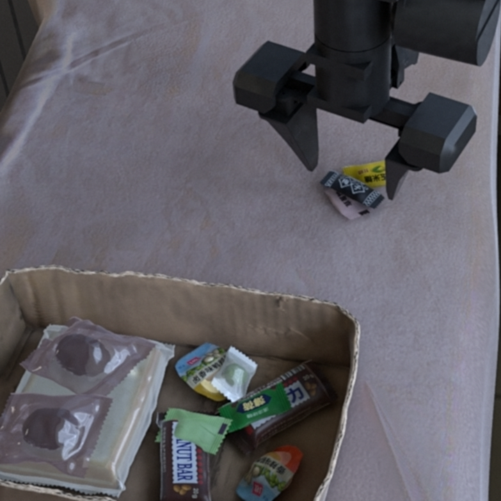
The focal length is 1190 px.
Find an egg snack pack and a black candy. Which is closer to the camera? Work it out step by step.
Egg snack pack: pixel (264, 469), depth ≈ 77.1 cm
Black candy: pixel (334, 183), depth ≈ 98.3 cm
Depths: 77.1 < 98.3
Closer: egg snack pack
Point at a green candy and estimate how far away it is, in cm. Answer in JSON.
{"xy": [257, 407], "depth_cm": 80.4}
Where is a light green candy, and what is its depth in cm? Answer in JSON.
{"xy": [208, 430], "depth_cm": 79.2}
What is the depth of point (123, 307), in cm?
86.5
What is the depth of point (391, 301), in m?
0.902
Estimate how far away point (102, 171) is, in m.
1.026
